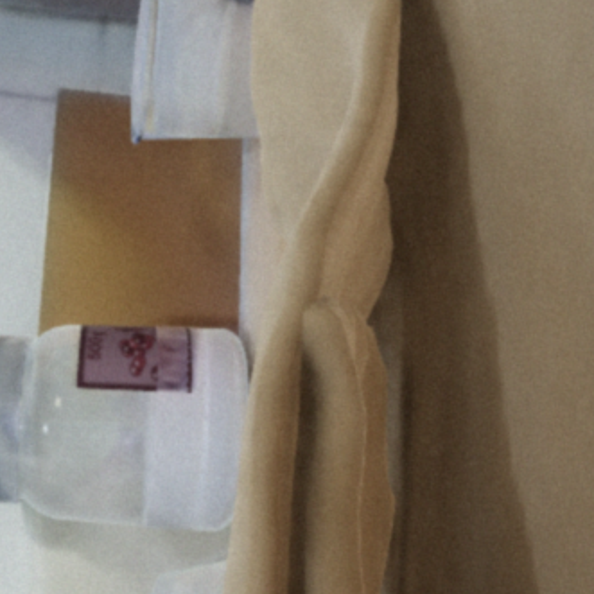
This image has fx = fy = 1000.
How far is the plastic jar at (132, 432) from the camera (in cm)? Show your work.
Physical size: about 13.2 cm
Opposite edges: (126, 523), (139, 327)
Size in pixels = sqrt((139 - 126)^2 + (523 - 327)^2) = 196 px
Depth = focal length * physical size / size in pixels = 1000 * 13.2 / 196 = 67.3 cm
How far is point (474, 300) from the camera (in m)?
0.18
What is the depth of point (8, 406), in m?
0.63
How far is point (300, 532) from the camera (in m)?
0.12
